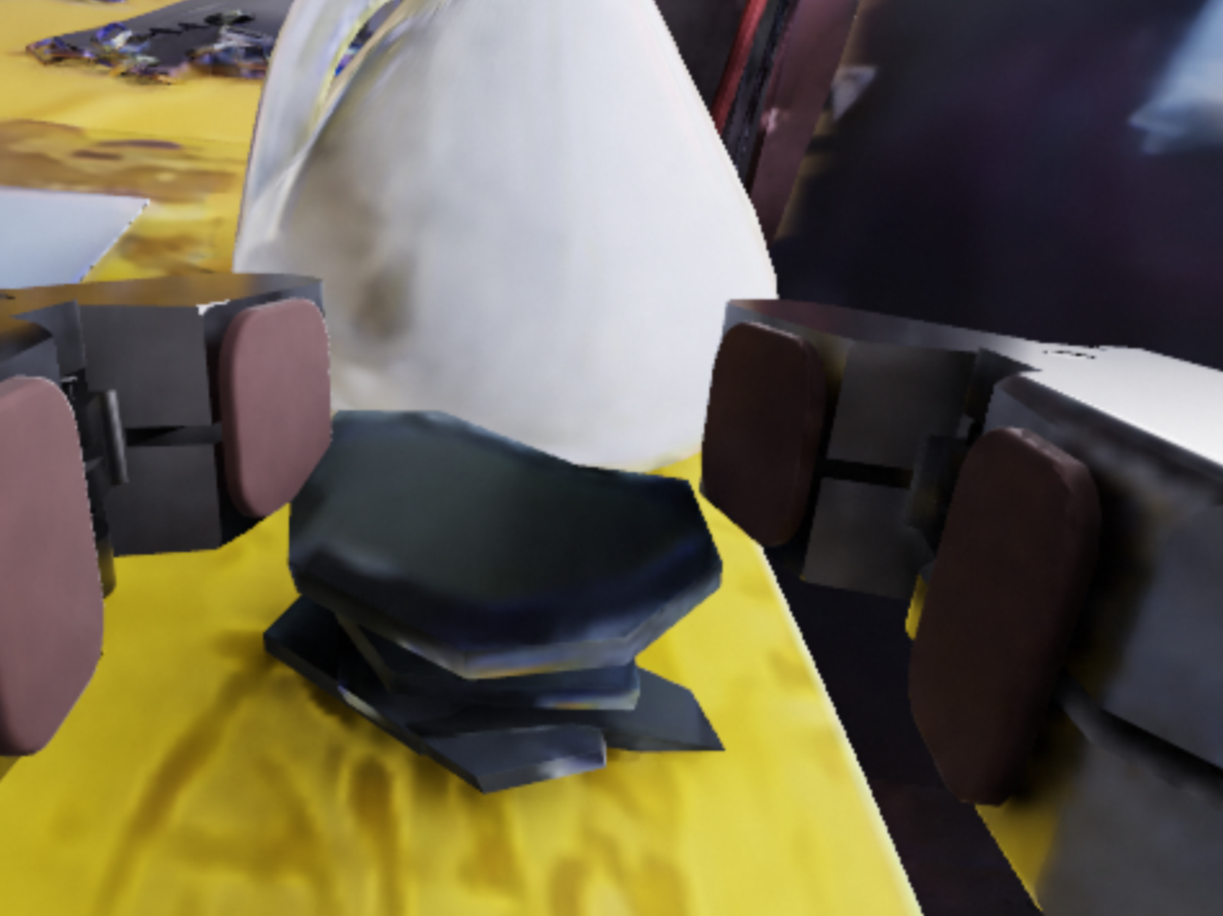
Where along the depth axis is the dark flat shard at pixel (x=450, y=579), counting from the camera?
126 mm
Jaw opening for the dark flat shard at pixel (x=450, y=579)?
65 mm
